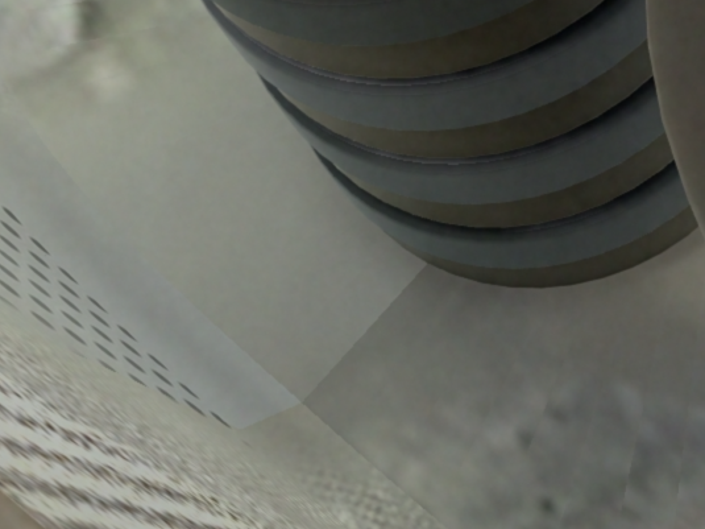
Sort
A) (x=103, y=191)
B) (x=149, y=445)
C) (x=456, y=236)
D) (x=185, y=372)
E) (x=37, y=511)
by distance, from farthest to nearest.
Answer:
(x=103, y=191)
(x=185, y=372)
(x=456, y=236)
(x=149, y=445)
(x=37, y=511)

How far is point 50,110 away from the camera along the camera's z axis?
40.3 centimetres

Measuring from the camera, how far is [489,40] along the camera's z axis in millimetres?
285

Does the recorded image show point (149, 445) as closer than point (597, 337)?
Yes

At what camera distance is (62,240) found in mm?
383

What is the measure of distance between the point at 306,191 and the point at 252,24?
0.293ft

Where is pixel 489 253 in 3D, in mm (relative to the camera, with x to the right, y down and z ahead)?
(21, -2, 344)

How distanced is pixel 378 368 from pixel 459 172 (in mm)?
58

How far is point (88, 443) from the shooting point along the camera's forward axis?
259 mm

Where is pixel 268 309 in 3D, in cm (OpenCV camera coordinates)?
(-1.4, 0.8, 37.5)

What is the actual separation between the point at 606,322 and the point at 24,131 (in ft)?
0.374

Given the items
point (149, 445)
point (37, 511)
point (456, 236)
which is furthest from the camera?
point (456, 236)

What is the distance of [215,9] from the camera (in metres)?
0.308

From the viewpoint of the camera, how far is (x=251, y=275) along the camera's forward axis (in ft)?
1.242

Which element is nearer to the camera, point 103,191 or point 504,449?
point 504,449

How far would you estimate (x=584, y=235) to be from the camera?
0.338m

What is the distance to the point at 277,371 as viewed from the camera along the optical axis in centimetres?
37.0

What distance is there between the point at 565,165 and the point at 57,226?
0.106 meters

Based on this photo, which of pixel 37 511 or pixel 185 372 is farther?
pixel 185 372

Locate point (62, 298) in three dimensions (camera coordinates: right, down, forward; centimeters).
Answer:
(-4.5, 0.5, 34.5)

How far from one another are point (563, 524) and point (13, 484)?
151 millimetres

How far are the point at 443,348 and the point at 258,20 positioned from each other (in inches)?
3.69

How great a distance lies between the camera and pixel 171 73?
0.398 m
